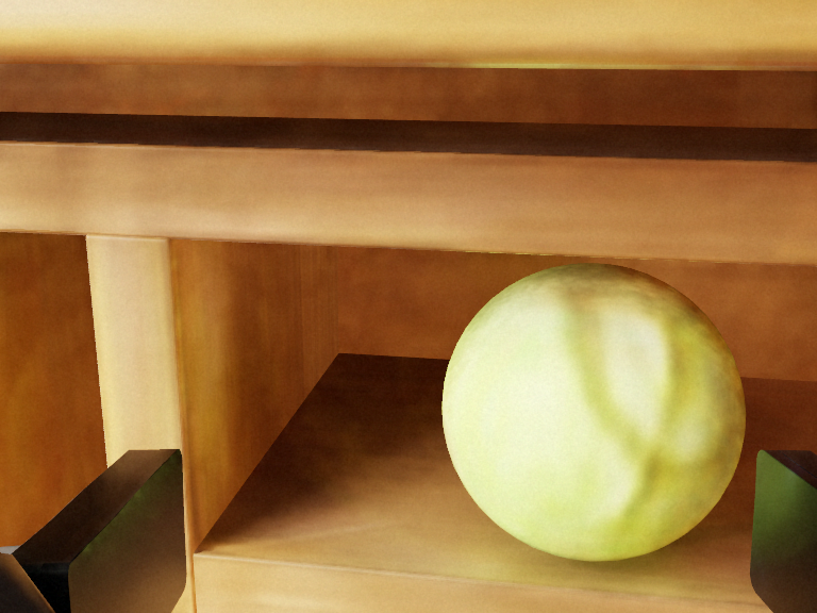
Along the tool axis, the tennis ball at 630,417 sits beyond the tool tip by 0.018 metres.
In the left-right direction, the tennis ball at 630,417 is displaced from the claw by 0.032 metres right.
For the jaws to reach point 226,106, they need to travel 0.075 metres left, 0.077 metres up and 0.175 metres forward.
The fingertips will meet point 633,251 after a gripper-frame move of 0.032 metres right, 0.036 metres up and 0.021 metres forward.
